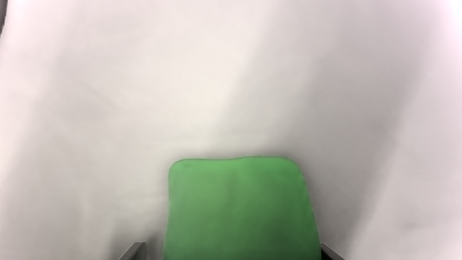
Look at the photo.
The gripper's remaining advance to be level with the spot at (15,251) is 2.3cm.
From the lens, the spot at (152,206) is about 14.8cm away.
Reaching the spot at (415,94) means the fingers travel 12.6cm right, 9.5cm up and 1.7cm forward.
Pointing the fingers straight at the spot at (15,251) calls for a shift of 14.2cm left and 1.0cm down.
